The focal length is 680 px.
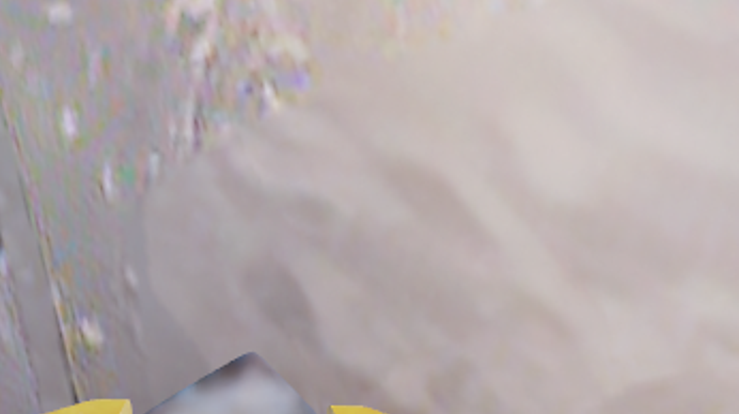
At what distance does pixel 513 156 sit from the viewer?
18.4cm

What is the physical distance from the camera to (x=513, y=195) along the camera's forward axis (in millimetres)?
184

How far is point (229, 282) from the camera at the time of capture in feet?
0.595

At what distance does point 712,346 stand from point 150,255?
141mm

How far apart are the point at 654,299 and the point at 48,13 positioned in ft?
0.584

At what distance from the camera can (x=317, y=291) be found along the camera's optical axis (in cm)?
18.1

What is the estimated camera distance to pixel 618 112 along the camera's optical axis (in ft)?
0.607

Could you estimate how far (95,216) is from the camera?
0.184 metres

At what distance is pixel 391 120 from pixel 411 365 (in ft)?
0.209

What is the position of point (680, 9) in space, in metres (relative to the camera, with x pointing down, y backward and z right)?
(-0.046, -0.186, 0.070)

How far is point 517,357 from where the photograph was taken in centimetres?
18.0

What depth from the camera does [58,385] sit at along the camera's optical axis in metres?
0.179

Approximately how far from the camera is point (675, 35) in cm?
18.6

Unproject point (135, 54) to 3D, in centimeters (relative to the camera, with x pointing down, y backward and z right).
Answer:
(-4.3, -18.7, -6.6)

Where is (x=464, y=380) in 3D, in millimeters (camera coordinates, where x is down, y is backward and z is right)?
(45, -179, 22)
